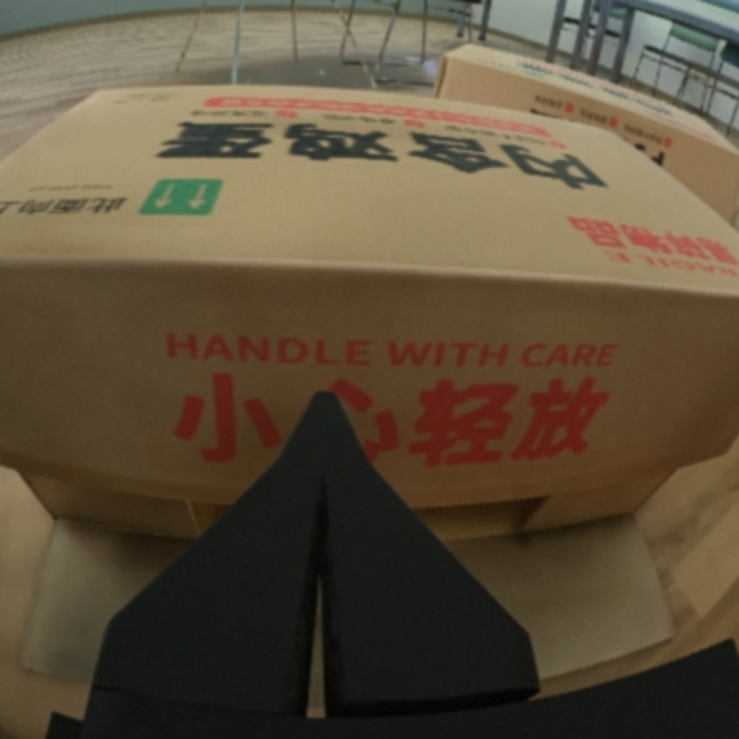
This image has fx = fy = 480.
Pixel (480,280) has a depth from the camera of 21.8 centimetres.
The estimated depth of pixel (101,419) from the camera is 23.7 centimetres.
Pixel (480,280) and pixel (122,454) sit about 21.6 centimetres from each other.
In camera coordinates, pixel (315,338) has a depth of 22.3 centimetres.
